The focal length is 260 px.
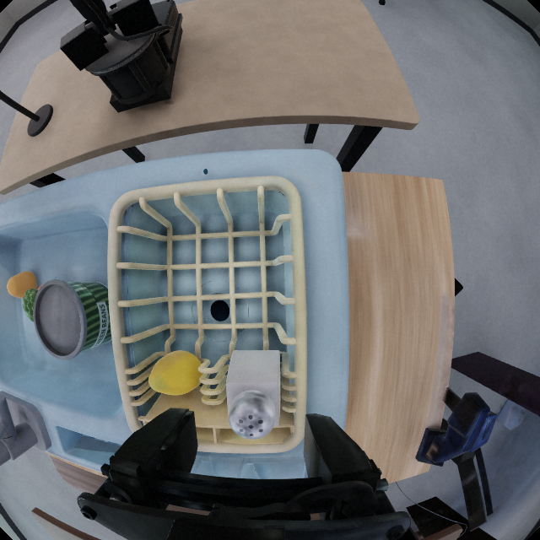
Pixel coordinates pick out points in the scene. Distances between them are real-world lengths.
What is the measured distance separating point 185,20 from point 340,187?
492mm

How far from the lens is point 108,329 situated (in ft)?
0.62

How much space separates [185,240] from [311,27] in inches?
17.27

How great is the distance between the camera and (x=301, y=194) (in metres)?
0.16

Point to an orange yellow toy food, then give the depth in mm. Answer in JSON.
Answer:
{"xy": [22, 283], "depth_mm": 186}

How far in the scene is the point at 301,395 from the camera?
0.15m

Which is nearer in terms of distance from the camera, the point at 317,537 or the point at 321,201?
the point at 317,537

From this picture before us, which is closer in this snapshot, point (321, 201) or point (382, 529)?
point (382, 529)

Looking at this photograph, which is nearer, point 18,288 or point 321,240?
point 321,240

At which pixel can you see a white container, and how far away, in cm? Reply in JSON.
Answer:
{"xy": [247, 380], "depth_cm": 13.4}

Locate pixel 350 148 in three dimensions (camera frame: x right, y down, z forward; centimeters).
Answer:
(16.9, -25.4, 48.0)

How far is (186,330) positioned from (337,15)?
58.6cm

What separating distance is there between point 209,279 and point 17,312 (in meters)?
0.26

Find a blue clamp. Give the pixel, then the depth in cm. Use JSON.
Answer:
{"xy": [464, 434], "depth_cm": 16.9}

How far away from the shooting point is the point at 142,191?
15.0 centimetres

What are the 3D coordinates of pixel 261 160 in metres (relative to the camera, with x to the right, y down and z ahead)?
(-0.006, -0.073, 0.160)

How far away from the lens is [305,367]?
5.80 inches

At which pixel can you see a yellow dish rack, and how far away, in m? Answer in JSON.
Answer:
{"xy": [213, 418], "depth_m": 0.154}

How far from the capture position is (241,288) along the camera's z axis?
0.693 feet

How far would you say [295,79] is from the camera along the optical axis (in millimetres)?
299

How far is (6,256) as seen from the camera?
19.0 cm
